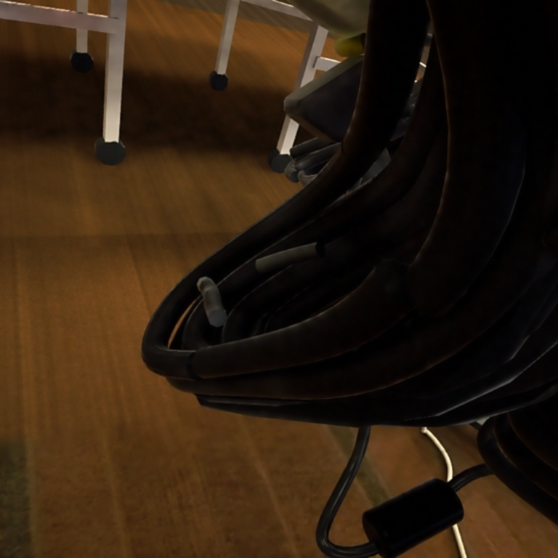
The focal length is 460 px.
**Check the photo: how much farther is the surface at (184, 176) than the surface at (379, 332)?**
1.45 m

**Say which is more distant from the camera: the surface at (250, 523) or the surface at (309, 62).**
the surface at (309, 62)

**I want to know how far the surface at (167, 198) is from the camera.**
1.40 m

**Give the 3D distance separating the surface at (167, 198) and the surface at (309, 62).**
0.63 m

